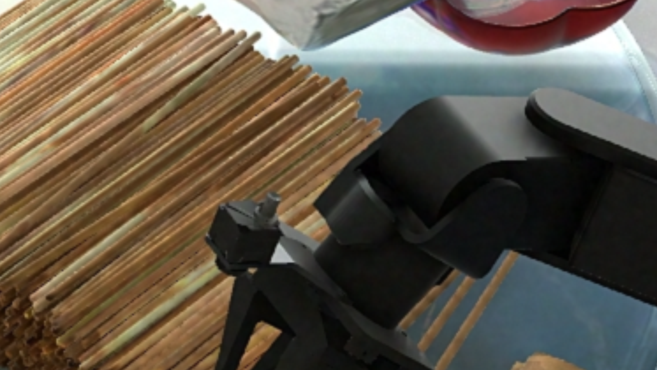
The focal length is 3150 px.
Q: Of the spot at pixel (272, 161) and the spot at pixel (430, 284), which has the smaller depth?
A: spot at pixel (430, 284)
Q: What is the depth value of the spot at pixel (150, 284) in m?
A: 1.81
Q: Give the depth of the spot at pixel (585, 0) relative to the camera. Use m.
A: 2.13
